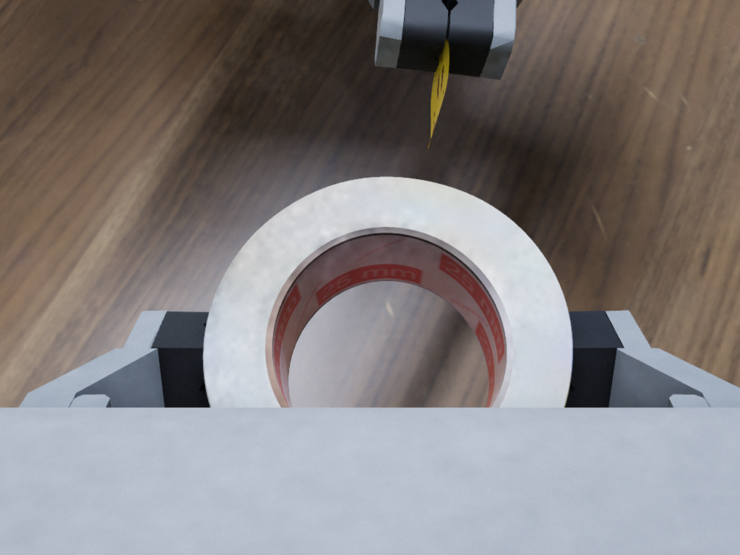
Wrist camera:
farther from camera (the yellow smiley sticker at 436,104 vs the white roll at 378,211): The yellow smiley sticker.
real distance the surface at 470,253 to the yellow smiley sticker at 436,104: 4.8 cm.
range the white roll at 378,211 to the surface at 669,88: 27.1 cm.
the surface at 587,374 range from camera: 16.0 cm.
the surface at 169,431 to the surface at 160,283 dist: 23.1 cm.
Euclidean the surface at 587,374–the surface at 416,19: 8.4 cm.
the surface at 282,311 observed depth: 16.4 cm.
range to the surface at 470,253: 16.4 cm.
